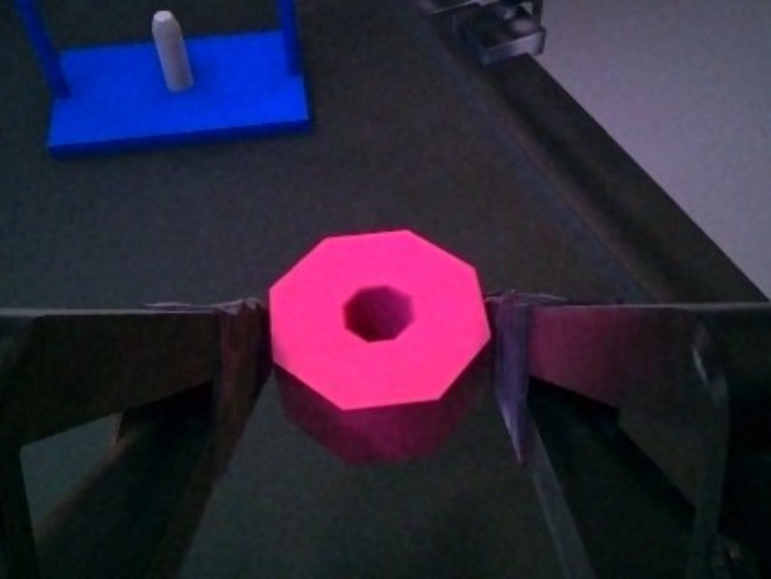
Prompt: For the next grasp on the holder at column 145, row 82, shift left or shift right?
Response: Left.

Prompt: How far must the jaws travel forward to reach the level of the holder at column 145, row 82?
Response: Around 0.130 m.

Prompt: How far above or below the gripper's pointing line is the holder at column 145, row 82 in the wrist camera image?
Response: 0.026 m up.

